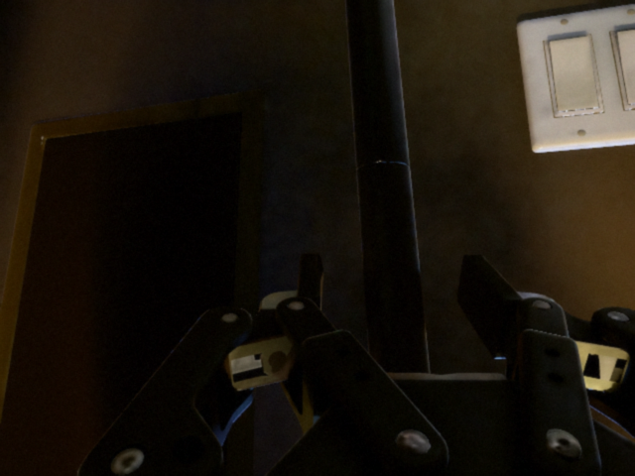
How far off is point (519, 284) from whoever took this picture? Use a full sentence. In this image, the depth of point (519, 284) is roughly 309 millimeters.
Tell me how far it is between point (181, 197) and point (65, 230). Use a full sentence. The vector from point (181, 197) to point (65, 230) has a length of 122 millimeters.
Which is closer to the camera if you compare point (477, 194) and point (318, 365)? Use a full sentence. In this photo, of point (477, 194) and point (318, 365), the one closer to the camera is point (318, 365).
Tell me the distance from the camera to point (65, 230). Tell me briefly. The camera is separated from point (65, 230) by 411 millimeters.
